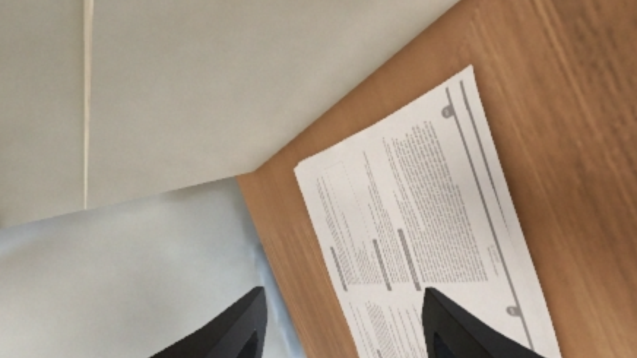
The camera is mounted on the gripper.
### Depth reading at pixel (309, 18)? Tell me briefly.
Maybe 0.172 m.

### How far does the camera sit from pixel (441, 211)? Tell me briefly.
0.243 m from the camera.

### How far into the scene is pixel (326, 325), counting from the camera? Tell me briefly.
0.402 m, roughly.

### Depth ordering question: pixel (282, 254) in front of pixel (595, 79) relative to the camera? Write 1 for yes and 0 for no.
0

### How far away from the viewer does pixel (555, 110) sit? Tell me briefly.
The camera is 0.183 m from pixel (555, 110).

